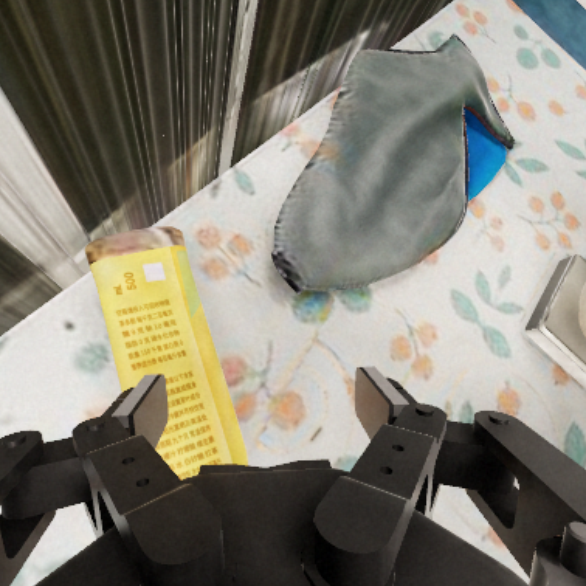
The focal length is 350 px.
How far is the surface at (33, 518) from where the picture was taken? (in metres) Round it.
0.08
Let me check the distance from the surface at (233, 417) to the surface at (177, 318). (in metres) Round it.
0.06
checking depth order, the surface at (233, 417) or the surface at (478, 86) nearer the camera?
surface at (233, 417)
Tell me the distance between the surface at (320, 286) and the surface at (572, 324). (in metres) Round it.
0.24
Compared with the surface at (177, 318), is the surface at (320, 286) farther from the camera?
yes
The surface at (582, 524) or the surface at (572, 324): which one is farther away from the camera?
surface at (572, 324)
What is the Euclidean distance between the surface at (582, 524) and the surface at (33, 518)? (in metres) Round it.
0.12
